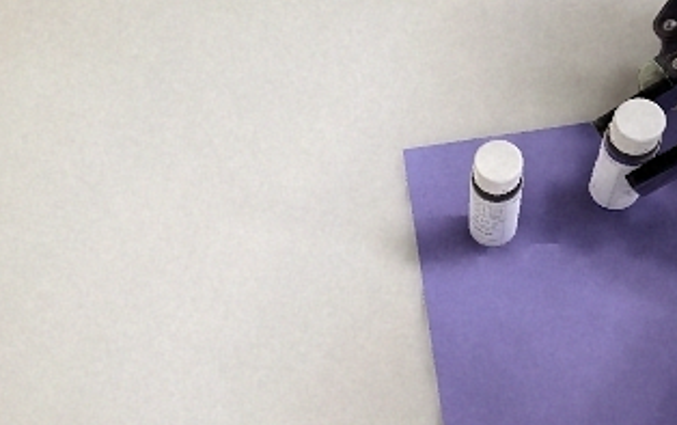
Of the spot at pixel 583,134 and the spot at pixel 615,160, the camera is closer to the spot at pixel 615,160.
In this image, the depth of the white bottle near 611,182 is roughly 42.7cm.
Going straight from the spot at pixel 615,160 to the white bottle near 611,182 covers 2.1cm.
